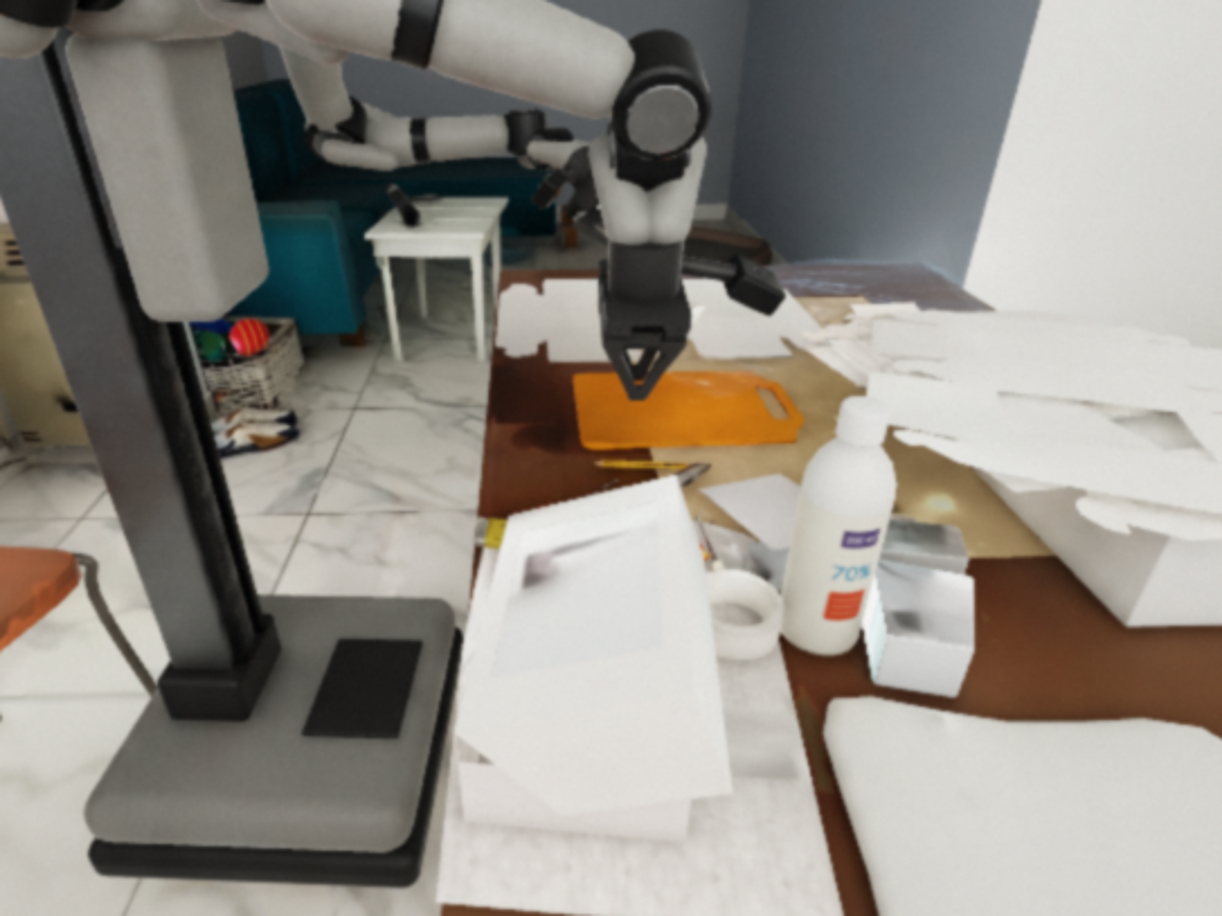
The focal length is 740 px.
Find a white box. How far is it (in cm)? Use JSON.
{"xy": [572, 653], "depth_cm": 37.8}
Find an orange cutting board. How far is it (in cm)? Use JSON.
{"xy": [678, 415], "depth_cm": 79.4}
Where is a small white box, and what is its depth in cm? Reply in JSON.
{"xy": [908, 656], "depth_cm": 46.0}
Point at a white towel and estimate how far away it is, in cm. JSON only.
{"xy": [759, 836], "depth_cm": 38.8}
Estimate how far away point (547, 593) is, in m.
0.427
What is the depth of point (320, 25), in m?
0.430
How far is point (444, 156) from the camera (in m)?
1.135
